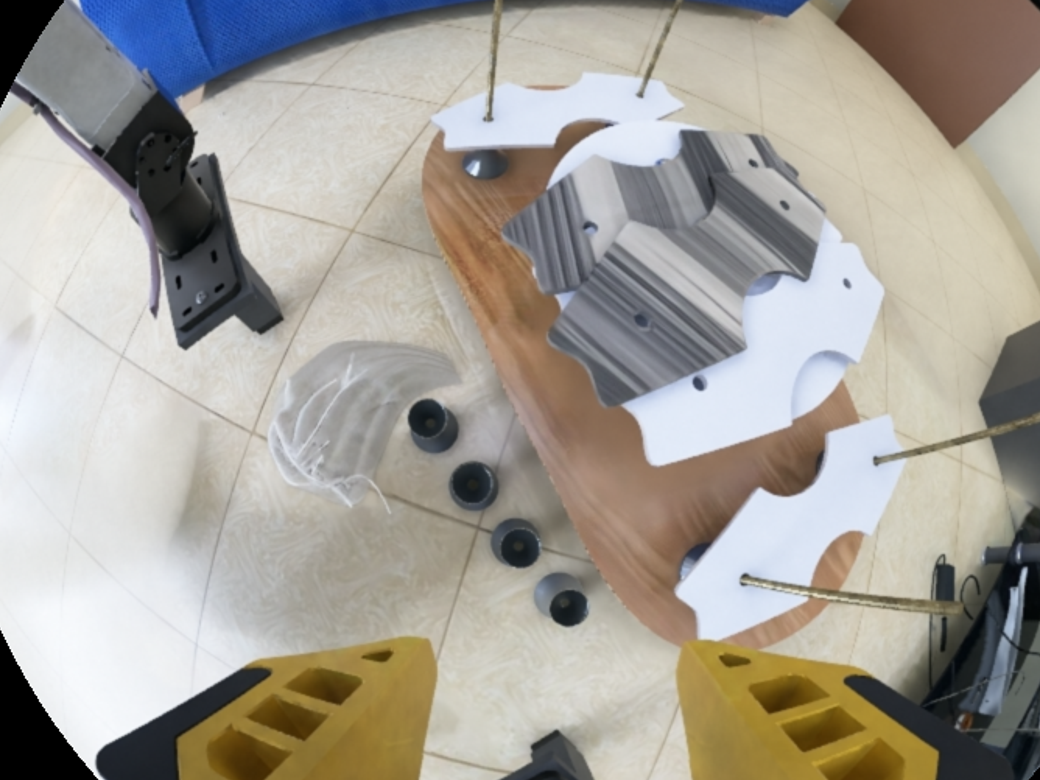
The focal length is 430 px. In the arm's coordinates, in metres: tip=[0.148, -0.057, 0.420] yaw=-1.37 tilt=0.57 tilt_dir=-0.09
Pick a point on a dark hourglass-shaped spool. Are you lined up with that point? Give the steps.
Dark hourglass-shaped spool: at (484, 478)
Going straight down, the gripper lands at: (498, 537)
Offset right in the image ≈ -0.015 m
Offset up in the image ≈ 0.059 m
Image right, in the arm's axes = (cos(yaw), sin(yaw)) = (cos(-1.37), sin(-1.37)) = (0.199, -0.980)
Image up, in the arm's axes = (-sin(yaw), cos(yaw)) = (0.980, 0.199)
Move = offset right × image right + offset up × image up = -0.015 × (0.199, -0.980) + 0.059 × (0.980, 0.199) = (0.055, 0.026) m
Target = tip + move = (0.148, -0.057) + (0.055, 0.026) = (0.203, -0.031) m
Distance to move = √(0.055² + 0.026²) = 0.061 m
Lined up (within 0.02 m)? 0.061 ≥ 0.02, so no
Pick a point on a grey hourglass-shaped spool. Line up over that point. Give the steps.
Grey hourglass-shaped spool: at (550, 587)
Going straight down, the gripper lands at: (498, 537)
Offset right in the image ≈ 0.053 m
Offset up in the image ≈ -0.054 m
Image right, in the arm's axes = (cos(yaw), sin(yaw)) = (cos(-1.37), sin(-1.37)) = (0.199, -0.980)
Image up, in the arm's axes = (-sin(yaw), cos(yaw)) = (0.980, 0.199)
Move = offset right × image right + offset up × image up = 0.053 × (0.199, -0.980) + (-0.054) × (0.980, 0.199) = (-0.042, -0.063) m
Target = tip + move = (0.148, -0.057) + (-0.042, -0.063) = (0.106, -0.120) m
Distance to move = √((-0.042)² + (-0.063)²) = 0.076 m
Lined up before moving (within 0.02 m)? 0.076 ≥ 0.02, so no
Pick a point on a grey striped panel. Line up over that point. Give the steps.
Grey striped panel: at (656, 189)
Going straight down, the gripper lands at: (498, 537)
Offset right in the image ≈ 0.098 m
Offset up in the image ≈ 0.257 m
Image right, in the arm's axes = (cos(yaw), sin(yaw)) = (cos(-1.37), sin(-1.37)) = (0.199, -0.980)
Image up, in the arm's axes = (-sin(yaw), cos(yaw)) = (0.980, 0.199)
Move = offset right × image right + offset up × image up = 0.098 × (0.199, -0.980) + 0.257 × (0.980, 0.199) = (0.271, -0.045) m
Target = tip + move = (0.148, -0.057) + (0.271, -0.045) = (0.419, -0.102) m
Distance to move = √(0.271² + (-0.045)²) = 0.275 m
Lined up before moving (within 0.02 m)? 0.275 ≥ 0.02, so no
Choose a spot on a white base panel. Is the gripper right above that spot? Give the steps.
White base panel: at (536, 126)
Going straight down, the gripper lands at: (498, 537)
Offset right in the image ≈ 0.012 m
Offset up in the image ≈ 0.388 m
Image right, in the arm's axes = (cos(yaw), sin(yaw)) = (cos(-1.37), sin(-1.37)) = (0.199, -0.980)
Image up, in the arm's axes = (-sin(yaw), cos(yaw)) = (0.980, 0.199)
Move = offset right × image right + offset up × image up = 0.012 × (0.199, -0.980) + 0.388 × (0.980, 0.199) = (0.383, 0.065) m
Target = tip + move = (0.148, -0.057) + (0.383, 0.065) = (0.531, 0.008) m
Distance to move = √(0.383² + 0.065²) = 0.388 m
Lined up (within 0.02 m)? 0.388 ≥ 0.02, so no
